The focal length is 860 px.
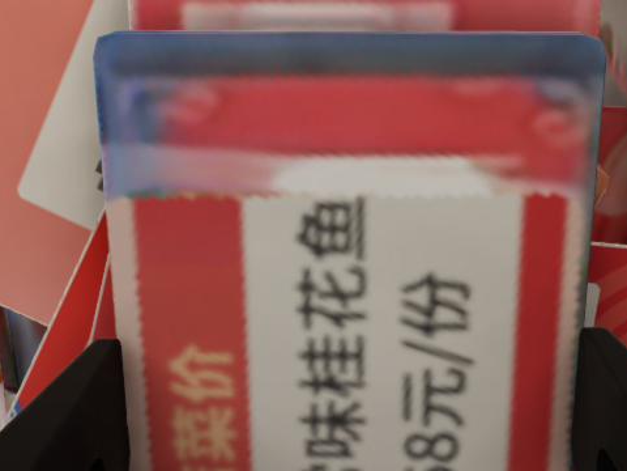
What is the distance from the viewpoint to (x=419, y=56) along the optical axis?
99mm

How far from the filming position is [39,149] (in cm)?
12.2

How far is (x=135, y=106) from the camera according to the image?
0.103 m

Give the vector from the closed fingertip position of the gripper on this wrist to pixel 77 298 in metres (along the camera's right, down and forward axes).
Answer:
(-0.039, -0.008, 0.012)

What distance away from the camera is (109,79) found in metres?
0.102

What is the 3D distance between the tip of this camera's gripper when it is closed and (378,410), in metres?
0.007

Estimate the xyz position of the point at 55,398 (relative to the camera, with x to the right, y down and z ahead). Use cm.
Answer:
(-2.8, 1.8, 9.6)

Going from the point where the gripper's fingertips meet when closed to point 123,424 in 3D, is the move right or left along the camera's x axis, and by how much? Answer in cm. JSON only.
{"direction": "left", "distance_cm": 2.9}

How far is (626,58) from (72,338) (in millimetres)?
103

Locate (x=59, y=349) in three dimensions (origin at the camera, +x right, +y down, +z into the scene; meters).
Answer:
(-0.037, 0.017, 0.127)

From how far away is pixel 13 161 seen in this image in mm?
122

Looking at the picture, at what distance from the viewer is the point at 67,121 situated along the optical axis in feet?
0.396

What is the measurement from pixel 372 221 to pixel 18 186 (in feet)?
0.172

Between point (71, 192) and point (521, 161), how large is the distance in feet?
0.207

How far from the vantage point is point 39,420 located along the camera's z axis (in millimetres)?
91

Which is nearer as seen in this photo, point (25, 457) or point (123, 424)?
point (25, 457)

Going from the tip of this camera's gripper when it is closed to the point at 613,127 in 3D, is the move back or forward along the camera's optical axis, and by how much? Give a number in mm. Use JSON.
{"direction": "forward", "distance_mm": 28}

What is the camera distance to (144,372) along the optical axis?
0.113 metres

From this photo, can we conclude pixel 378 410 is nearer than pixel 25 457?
No

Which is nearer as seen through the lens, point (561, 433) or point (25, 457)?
point (25, 457)

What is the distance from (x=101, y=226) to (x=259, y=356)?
0.101 feet

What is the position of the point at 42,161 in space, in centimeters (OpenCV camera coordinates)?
(-3.8, -1.0, 12.2)

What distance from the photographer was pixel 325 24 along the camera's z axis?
0.108 metres

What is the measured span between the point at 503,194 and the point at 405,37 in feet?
0.073
